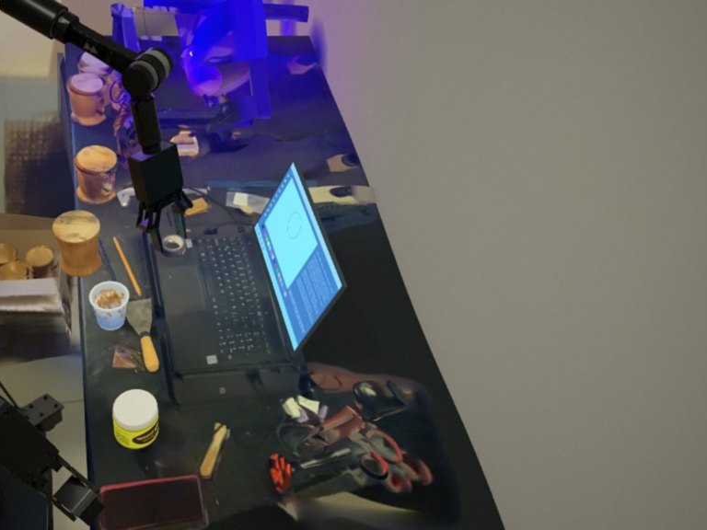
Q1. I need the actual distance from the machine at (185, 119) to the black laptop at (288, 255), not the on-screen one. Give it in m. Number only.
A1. 0.45

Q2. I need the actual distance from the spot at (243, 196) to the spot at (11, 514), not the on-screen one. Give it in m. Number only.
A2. 0.88

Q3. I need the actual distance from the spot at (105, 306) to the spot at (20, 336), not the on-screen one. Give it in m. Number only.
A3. 0.89

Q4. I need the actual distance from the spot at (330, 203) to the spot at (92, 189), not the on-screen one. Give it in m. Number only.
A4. 0.54

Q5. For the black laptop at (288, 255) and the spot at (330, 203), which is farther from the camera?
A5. spot at (330, 203)

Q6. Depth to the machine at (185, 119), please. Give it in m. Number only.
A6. 1.80

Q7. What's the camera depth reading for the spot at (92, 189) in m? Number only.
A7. 1.74

